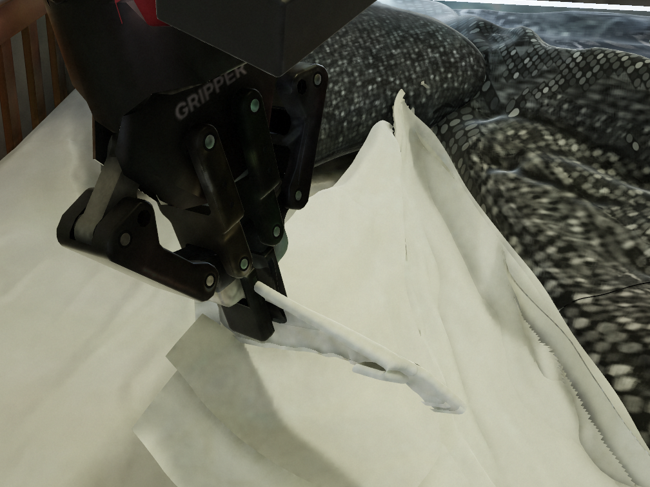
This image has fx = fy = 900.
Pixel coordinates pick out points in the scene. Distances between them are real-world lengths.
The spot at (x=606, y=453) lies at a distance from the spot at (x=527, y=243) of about 29.7 cm.
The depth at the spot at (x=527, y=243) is 78.7 cm.
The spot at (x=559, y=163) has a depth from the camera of 85.6 cm.
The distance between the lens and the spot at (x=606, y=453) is 51.7 cm.
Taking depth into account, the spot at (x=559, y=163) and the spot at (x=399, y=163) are 15.9 cm apart.
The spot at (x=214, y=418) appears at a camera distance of 40.6 cm.
